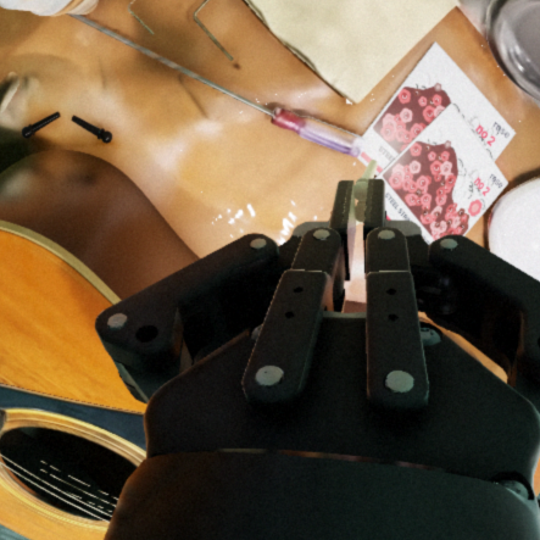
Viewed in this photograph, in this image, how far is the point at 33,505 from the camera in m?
0.274

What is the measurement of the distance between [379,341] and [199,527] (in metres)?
0.056

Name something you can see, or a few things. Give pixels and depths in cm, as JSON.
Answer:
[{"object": "beige cloth", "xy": [323, 14], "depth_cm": 22.7}]

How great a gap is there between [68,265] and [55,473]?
1.013 feet

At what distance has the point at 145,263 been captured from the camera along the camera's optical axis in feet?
0.764

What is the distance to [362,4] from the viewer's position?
0.739 ft

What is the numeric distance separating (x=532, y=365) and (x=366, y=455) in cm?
4.1

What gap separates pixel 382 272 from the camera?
0.111m

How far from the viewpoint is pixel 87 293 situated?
0.601ft

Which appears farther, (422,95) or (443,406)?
(422,95)

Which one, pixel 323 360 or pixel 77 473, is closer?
pixel 323 360

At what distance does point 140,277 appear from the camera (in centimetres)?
22.0

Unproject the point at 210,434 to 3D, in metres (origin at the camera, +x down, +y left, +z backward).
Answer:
(0.033, 0.013, -0.088)

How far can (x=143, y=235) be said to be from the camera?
0.813 feet

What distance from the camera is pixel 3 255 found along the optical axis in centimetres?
17.3

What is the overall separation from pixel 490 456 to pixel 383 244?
70mm

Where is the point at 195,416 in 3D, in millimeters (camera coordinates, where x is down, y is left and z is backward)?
(31, 16, -92)

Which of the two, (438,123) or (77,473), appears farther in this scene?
(77,473)
